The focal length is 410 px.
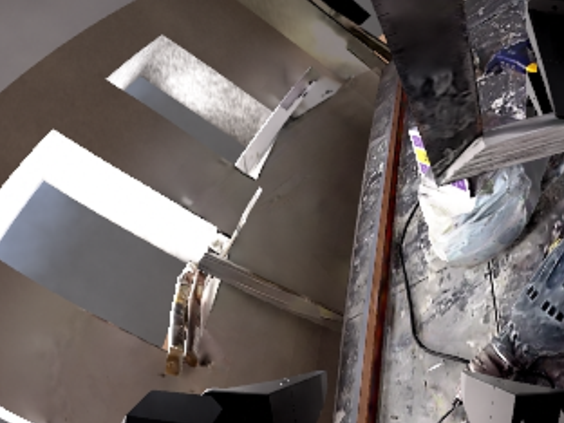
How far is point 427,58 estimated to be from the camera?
151 mm

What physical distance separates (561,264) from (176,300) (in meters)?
0.656

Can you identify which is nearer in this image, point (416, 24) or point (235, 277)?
point (416, 24)

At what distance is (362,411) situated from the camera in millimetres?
473

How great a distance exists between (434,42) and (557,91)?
0.093m

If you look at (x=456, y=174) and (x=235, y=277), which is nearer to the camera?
(x=456, y=174)

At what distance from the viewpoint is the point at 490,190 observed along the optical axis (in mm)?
428

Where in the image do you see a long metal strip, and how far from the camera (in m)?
(367, 416), 0.462 m

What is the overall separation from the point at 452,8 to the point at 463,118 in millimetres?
66

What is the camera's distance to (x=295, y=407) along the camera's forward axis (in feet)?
0.492

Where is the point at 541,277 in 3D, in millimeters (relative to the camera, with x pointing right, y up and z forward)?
(225, -52, 301)

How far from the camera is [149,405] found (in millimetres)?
126

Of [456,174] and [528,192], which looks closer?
[456,174]

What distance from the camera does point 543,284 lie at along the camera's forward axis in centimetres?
29.5

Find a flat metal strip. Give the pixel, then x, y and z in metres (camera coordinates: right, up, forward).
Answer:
[440, 94], at (0.067, 0.054, 0.168)

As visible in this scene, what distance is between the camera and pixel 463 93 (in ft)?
0.547

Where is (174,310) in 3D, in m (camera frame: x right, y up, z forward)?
(-0.202, -0.169, 0.720)

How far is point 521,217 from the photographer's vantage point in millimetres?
419

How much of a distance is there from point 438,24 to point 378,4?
0.025 m
